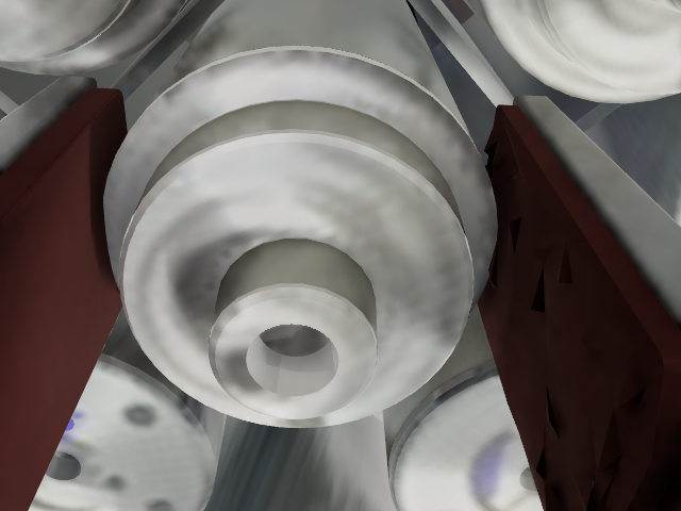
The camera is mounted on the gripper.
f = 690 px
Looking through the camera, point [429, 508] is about 9.2 centimeters away.
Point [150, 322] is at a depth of 6.1 centimeters.
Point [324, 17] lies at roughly 7.0 centimeters from the camera.
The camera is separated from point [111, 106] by 6.7 centimeters.
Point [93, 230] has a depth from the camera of 6.3 centimeters.
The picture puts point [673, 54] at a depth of 6.9 centimeters.
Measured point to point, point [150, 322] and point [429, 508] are 5.1 centimeters apart.
